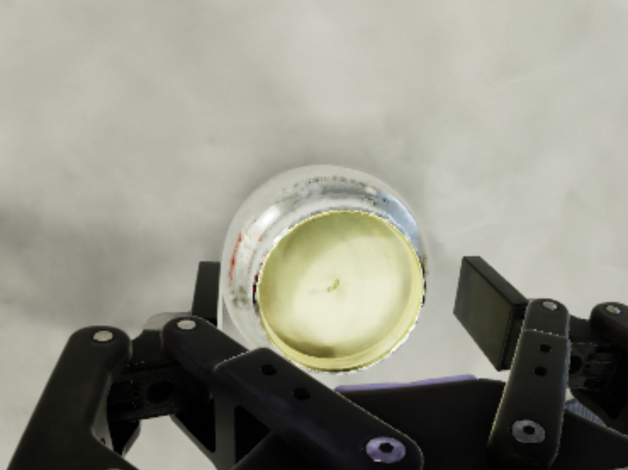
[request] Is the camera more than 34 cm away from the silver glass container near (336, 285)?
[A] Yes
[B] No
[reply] B
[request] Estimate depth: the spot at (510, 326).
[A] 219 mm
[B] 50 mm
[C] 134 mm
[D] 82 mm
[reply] C
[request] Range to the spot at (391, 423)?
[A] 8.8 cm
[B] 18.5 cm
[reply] A
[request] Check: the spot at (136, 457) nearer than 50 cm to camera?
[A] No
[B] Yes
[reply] B
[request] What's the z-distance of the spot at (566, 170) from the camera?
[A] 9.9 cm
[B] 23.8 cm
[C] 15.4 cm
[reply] B
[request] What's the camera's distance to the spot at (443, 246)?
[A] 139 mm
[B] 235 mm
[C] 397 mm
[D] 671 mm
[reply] B
